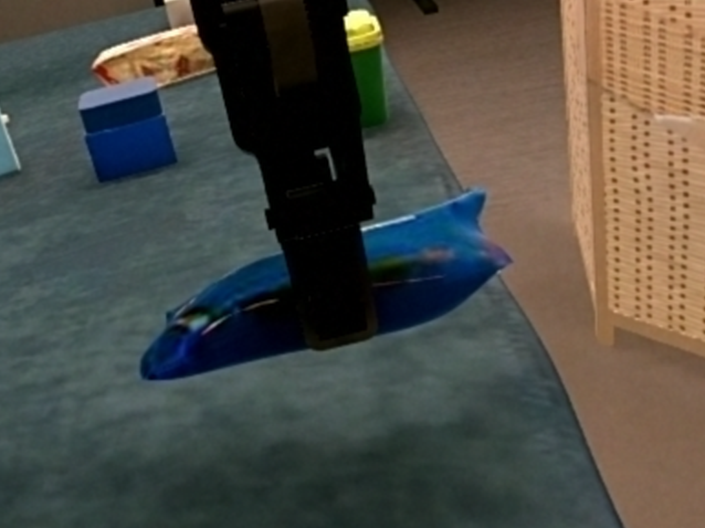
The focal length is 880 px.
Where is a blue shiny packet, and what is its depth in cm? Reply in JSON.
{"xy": [415, 253], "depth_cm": 26.2}
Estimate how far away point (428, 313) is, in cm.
26.1
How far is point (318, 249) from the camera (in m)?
0.234
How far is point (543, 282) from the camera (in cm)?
188.1
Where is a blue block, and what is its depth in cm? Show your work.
Pixel: (115, 130)
Edge pixels: (86, 139), (166, 118)
Size in the image = √((166 − 86)² + (139 − 118)²) = 83 px
Physical size ≈ 6.0 cm
Depth = focal length × physical size ÷ size in the image = 880 × 6.0 ÷ 83 = 63.6 cm
